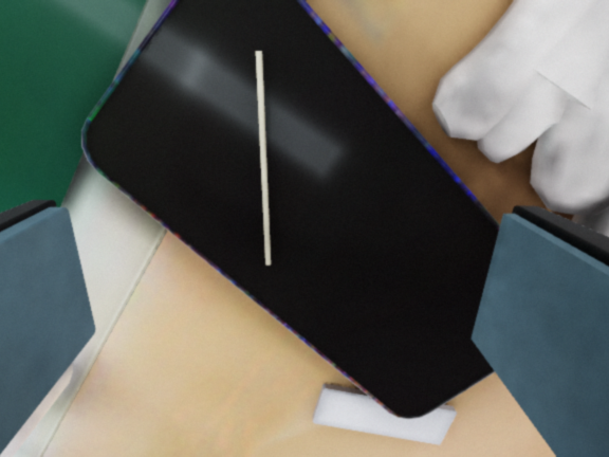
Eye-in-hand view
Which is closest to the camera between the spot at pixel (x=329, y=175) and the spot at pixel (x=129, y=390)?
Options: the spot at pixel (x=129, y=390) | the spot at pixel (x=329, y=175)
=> the spot at pixel (x=329, y=175)
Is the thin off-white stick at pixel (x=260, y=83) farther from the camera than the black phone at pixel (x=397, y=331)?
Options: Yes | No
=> No
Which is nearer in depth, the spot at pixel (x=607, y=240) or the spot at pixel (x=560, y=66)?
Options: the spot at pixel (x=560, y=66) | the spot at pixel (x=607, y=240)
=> the spot at pixel (x=607, y=240)
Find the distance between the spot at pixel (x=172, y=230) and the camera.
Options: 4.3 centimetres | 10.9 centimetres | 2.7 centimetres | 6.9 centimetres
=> 10.9 centimetres
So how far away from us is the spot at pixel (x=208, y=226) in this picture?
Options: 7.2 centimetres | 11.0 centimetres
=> 11.0 centimetres
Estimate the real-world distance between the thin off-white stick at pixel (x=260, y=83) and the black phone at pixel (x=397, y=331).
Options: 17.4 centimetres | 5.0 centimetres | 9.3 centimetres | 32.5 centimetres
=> 9.3 centimetres
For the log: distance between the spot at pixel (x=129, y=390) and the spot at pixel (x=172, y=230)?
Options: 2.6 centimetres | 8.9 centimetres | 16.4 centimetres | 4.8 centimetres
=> 8.9 centimetres
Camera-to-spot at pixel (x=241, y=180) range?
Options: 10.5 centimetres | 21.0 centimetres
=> 10.5 centimetres
